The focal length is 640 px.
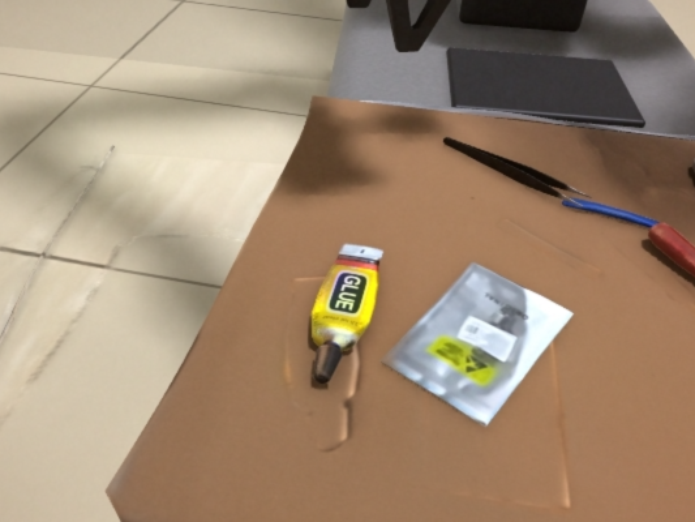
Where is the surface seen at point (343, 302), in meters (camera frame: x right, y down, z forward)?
(-0.002, 0.023, 0.356)

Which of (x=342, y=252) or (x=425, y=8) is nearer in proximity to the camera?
(x=425, y=8)

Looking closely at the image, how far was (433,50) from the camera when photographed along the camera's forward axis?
774 mm

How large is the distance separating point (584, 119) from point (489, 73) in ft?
0.40

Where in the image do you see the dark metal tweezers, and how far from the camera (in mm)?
[532,178], 455 mm

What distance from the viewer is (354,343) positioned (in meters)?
0.34

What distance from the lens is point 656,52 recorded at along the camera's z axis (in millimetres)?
801

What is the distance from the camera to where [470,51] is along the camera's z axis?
29.89 inches

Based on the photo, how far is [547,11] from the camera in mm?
820

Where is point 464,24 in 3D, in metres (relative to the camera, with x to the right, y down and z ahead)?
(0.154, -0.311, 0.840)

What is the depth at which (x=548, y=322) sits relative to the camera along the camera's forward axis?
0.36 m

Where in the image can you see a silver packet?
(453, 353)

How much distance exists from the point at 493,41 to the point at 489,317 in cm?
55.1

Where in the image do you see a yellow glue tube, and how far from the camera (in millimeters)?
(339,295), 361 millimeters

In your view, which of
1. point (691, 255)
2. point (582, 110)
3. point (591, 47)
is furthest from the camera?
point (591, 47)

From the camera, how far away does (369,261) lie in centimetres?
39.1

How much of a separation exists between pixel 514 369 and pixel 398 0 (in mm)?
208

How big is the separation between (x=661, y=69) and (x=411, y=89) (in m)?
0.32

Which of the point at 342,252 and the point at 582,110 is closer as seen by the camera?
the point at 342,252

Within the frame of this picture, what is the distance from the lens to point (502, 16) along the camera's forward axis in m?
0.83
